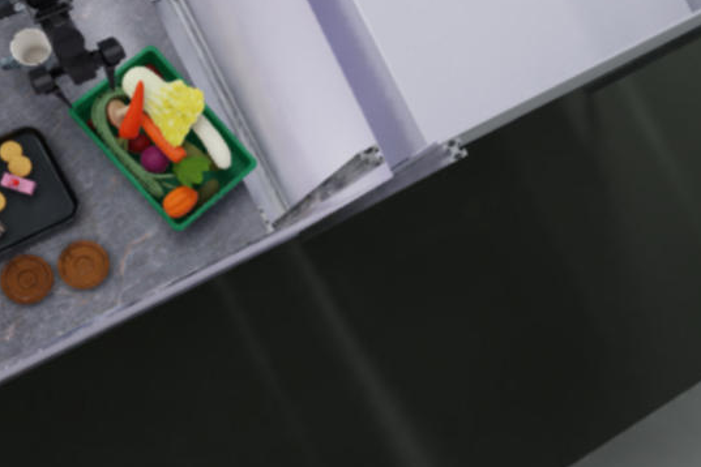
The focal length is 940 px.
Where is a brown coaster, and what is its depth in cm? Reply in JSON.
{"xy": [35, 273], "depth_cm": 209.6}
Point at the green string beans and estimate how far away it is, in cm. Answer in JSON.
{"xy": [102, 124], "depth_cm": 212.1}
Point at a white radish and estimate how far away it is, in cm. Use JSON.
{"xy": [219, 151], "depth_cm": 214.7}
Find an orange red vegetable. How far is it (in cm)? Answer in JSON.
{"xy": [132, 121], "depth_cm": 210.2}
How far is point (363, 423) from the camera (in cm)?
302.5
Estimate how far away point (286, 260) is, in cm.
301.7
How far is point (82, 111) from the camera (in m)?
2.162
